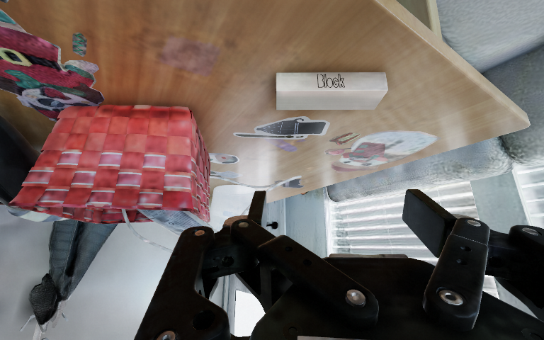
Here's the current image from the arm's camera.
**Seen from the camera, which is farther off, the white cable at (267, 186) or the block at (296, 95)? Format: JSON**
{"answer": "white cable"}

**What distance is the spot at pixel (508, 195) from the camera at (centimeters)? Format: JSON**
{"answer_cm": 98.9}

**Which has the larger depth value, the spot at pixel (109, 133) or the spot at pixel (255, 66)? Format: JSON**
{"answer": "spot at pixel (109, 133)"}

**checking depth order, the spot at pixel (168, 262) or the red basket at (129, 149) nearer the camera? Format: JSON**
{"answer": "spot at pixel (168, 262)"}

**Is the distance from the camera to the spot at pixel (483, 88) smaller than the distance from the camera to the spot at pixel (133, 4)? Format: JSON**
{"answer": false}

